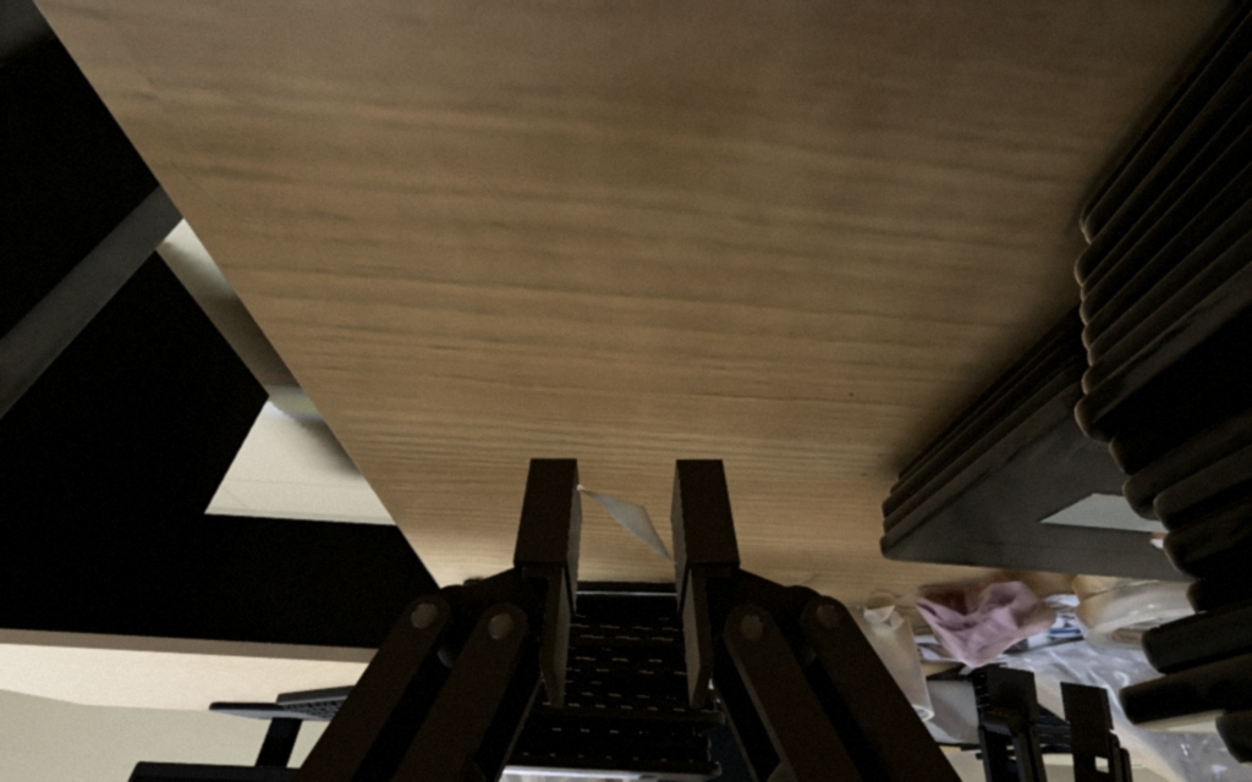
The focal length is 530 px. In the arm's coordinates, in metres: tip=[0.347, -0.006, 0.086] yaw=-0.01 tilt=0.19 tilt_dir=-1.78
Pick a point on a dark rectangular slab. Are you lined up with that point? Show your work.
Dark rectangular slab: at (909, 488)
Where the gripper would land: (636, 266)
Gap right in the picture ~ 0.097 m
Gap up in the picture ~ -0.080 m
Picture right, in the arm's axes = (cos(yaw), sin(yaw)) = (cos(-0.01), sin(-0.01)) = (1.000, -0.010)
Picture up, in the arm's axes = (-sin(yaw), cos(yaw)) = (0.010, 1.000)
Move = gap right * picture right + gap up * picture up = 0.097 * (1.000, -0.010) + (-0.080) * (0.010, 1.000) = (0.096, -0.081) m
New position = tip + move = (0.347, -0.006) + (0.096, -0.081) = (0.443, -0.087) m
Distance to move = sqrt(0.096**2 + (-0.081)**2) = 0.126 m
Lined up (within 0.02 m)? 0.126 >= 0.02, so no
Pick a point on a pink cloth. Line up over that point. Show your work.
Pink cloth: at (975, 626)
Where the gripper would land: (636, 266)
Gap right in the picture ~ 0.190 m
Gap up in the picture ~ -0.225 m
Picture right, in the arm's axes = (cos(yaw), sin(yaw)) = (cos(-0.01), sin(-0.01)) = (1.000, -0.010)
Picture up, in the arm's axes = (-sin(yaw), cos(yaw)) = (0.010, 1.000)
Move = gap right * picture right + gap up * picture up = 0.190 * (1.000, -0.010) + (-0.225) * (0.010, 1.000) = (0.188, -0.227) m
New position = tip + move = (0.347, -0.006) + (0.188, -0.227) = (0.535, -0.233) m
Distance to move = sqrt(0.188**2 + (-0.227)**2) = 0.295 m
Lined up before moving (within 0.02 m)? 0.295 >= 0.02, so no
